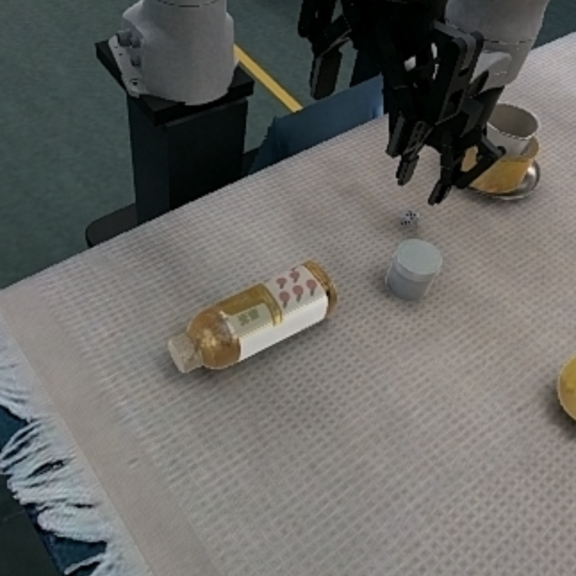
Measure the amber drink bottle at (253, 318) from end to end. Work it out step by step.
True size ~ 15.6 cm
Edge pixels: (197, 347), (331, 280)
Size in the image = sqrt((331 - 197)**2 + (347 - 280)**2) = 150 px
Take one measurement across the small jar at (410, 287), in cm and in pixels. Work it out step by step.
True size ~ 4.8 cm
Edge pixels: (385, 277), (426, 293)
Size in the image = sqrt((426 - 385)**2 + (293 - 277)**2) = 44 px
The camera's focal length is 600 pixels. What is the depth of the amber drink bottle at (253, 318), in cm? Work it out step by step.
Depth = focal length * true size / size in the image = 600 * 15.6 / 150 = 62.4 cm
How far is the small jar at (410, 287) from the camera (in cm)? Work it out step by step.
Depth = focal length * true size / size in the image = 600 * 4.8 / 44 = 65.5 cm
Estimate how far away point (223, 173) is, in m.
1.005
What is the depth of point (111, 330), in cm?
63.5
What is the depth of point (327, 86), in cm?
49.1
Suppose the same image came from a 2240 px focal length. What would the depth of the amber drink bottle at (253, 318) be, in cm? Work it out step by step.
Depth = focal length * true size / size in the image = 2240 * 15.6 / 150 = 233.0 cm
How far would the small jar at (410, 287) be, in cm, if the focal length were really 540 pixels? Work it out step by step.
Depth = focal length * true size / size in the image = 540 * 4.8 / 44 = 58.9 cm
